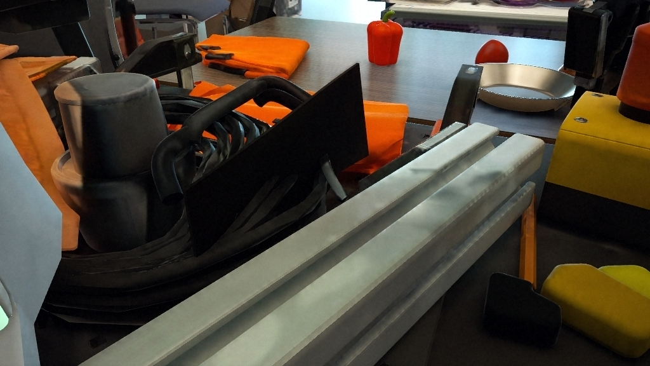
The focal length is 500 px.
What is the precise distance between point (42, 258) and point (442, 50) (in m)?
0.741

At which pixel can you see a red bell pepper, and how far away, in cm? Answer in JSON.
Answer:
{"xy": [383, 33], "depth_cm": 67.1}

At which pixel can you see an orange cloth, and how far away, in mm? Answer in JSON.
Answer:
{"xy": [269, 60], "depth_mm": 657}

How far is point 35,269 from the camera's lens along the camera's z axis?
0.123 metres

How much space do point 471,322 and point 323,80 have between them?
0.479m

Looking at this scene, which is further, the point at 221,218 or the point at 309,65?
the point at 309,65

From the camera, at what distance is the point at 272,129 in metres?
0.197

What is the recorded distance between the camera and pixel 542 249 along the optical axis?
25.2 centimetres

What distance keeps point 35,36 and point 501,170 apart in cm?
129.4

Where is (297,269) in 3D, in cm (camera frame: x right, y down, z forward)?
(-0.9, 2.8, 15.7)

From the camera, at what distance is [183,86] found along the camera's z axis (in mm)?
468

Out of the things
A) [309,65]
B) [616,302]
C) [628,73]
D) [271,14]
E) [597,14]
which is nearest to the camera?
[616,302]

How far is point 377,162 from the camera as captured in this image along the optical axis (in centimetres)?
28.4

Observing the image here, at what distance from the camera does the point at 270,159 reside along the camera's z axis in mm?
201

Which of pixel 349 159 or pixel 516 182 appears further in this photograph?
pixel 349 159

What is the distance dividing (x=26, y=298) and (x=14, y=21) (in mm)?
871

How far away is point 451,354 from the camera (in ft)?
0.633

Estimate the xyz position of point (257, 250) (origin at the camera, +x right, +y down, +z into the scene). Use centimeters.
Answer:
(-2.9, 2.8, 20.9)

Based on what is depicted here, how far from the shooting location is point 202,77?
64.7cm
